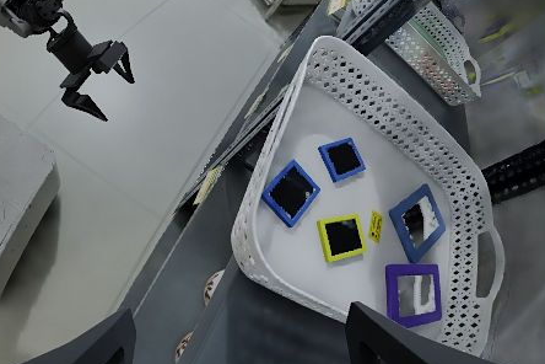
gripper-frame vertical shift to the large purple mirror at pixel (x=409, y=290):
Down 14.2 centimeters.
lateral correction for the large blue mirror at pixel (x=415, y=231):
Right 21.6 centimeters.
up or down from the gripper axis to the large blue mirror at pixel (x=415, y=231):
Down.
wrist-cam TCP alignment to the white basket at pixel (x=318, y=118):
Right 9.1 centimeters and up 3.0 centimeters.
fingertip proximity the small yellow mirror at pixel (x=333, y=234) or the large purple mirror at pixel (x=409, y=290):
The small yellow mirror.
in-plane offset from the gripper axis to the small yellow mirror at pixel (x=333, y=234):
Right 9.0 centimeters and down 6.5 centimeters.
